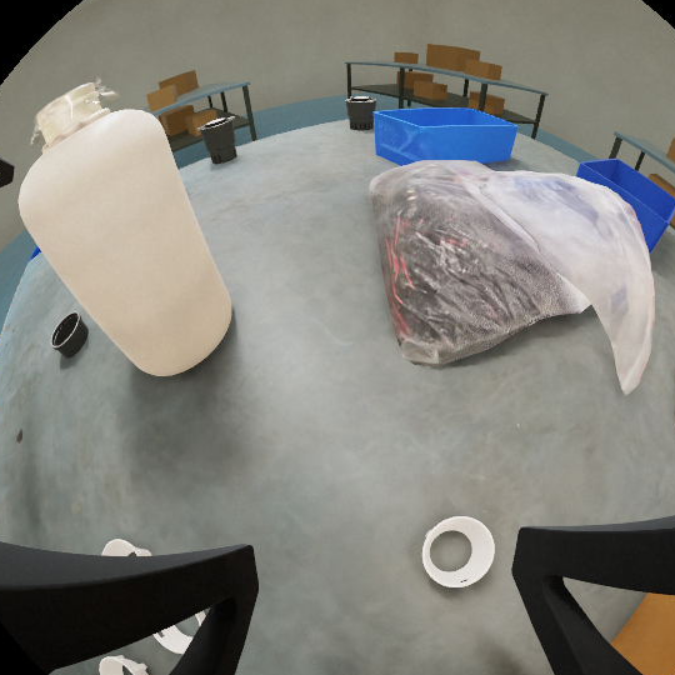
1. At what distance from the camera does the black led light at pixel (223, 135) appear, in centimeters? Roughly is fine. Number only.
46
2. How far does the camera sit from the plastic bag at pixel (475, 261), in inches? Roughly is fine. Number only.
8
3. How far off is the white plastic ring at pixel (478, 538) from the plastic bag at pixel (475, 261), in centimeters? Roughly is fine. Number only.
18
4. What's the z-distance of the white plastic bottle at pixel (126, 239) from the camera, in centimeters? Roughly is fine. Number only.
13
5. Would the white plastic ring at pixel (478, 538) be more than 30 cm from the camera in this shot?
No.
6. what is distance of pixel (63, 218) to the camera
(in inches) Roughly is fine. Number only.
4
